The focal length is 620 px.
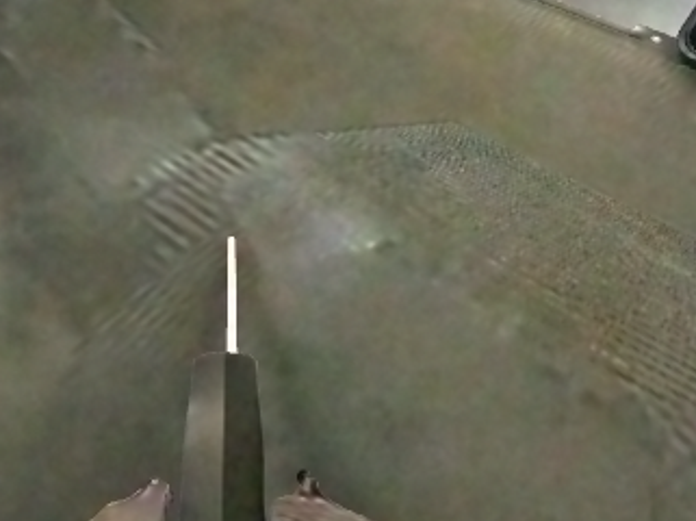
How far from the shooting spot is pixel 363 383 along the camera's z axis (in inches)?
6.65

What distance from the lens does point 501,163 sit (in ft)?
0.74

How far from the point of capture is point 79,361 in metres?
0.16

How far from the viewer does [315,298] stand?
181 mm

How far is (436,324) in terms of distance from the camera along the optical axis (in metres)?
0.18

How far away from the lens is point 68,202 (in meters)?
0.19

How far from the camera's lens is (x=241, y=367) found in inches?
4.19

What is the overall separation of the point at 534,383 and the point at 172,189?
119mm

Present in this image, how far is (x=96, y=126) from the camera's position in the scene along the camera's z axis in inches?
8.20

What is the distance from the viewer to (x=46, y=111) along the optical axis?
20.9cm

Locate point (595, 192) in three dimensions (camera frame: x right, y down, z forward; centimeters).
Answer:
(7.8, -2.5, 22.3)

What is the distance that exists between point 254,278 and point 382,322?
0.125 ft

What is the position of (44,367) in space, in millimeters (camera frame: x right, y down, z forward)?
(-81, 28, 155)

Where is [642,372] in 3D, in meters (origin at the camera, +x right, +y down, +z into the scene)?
(0.073, 0.027, 0.185)

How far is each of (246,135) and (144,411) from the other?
0.10 m

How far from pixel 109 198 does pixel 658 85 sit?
0.704 ft
